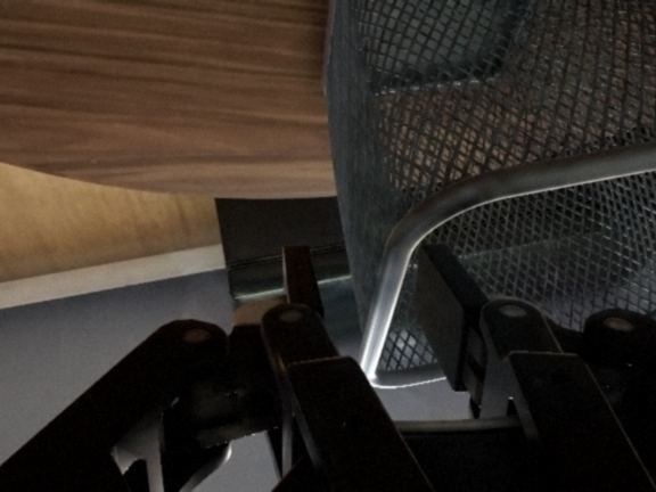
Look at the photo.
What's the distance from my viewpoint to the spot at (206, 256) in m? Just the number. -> 2.071
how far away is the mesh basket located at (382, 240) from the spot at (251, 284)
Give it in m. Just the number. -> 1.391
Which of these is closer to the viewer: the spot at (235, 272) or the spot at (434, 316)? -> spot at (434, 316)
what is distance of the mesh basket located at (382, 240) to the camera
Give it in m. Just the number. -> 0.143
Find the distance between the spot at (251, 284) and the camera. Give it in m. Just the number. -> 1.518
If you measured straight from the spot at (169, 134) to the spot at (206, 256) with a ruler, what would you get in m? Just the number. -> 1.862
